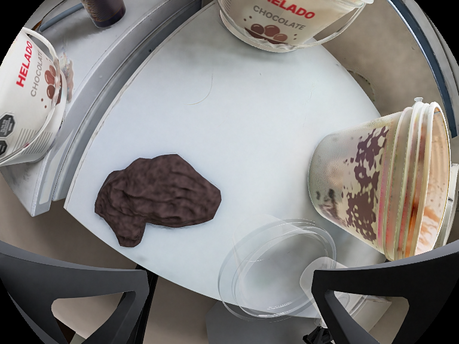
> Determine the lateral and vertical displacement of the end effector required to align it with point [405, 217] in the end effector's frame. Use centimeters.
Go 14.6cm right and 2.2cm up.
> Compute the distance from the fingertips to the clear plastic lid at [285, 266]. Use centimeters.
Around 8.5cm, I'd say.
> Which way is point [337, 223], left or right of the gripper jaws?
My answer: right.
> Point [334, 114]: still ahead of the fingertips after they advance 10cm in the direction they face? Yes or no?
Yes
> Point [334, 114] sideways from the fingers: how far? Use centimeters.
18.9cm right or so.
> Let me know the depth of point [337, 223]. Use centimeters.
The depth is 21.0cm.
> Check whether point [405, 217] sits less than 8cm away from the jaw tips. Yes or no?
No
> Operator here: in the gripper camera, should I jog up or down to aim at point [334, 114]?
It's up.
